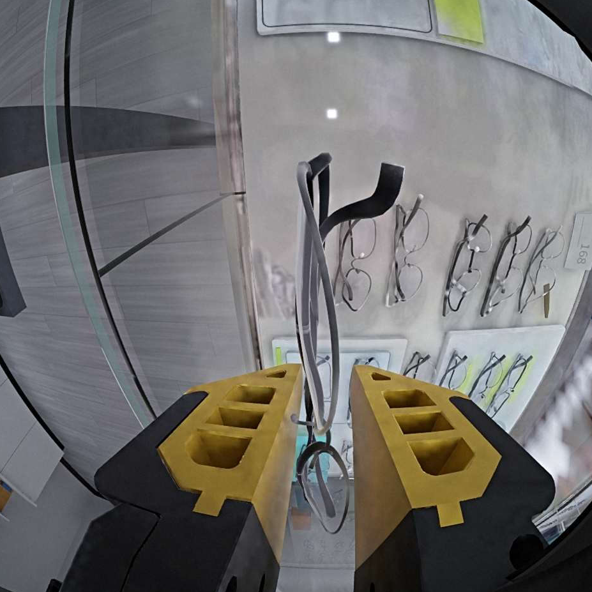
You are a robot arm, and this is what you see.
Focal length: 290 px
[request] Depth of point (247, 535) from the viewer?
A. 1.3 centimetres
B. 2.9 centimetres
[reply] B
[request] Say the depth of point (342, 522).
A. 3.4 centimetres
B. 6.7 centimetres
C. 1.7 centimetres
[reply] B
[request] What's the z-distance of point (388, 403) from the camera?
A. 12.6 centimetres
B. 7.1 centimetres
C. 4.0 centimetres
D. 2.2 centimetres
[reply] B
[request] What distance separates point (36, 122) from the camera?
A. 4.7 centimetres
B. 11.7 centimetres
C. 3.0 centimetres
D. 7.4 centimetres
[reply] B
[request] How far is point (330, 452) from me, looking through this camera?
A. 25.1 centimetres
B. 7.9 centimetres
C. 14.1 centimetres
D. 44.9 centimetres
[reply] B
